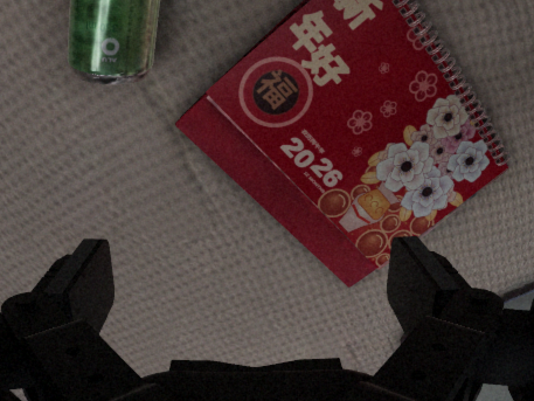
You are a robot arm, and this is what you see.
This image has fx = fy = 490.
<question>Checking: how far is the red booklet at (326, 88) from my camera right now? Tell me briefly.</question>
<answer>It's 31.6 cm away.</answer>
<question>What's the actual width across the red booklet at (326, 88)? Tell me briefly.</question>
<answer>Looks like 17.9 cm.</answer>
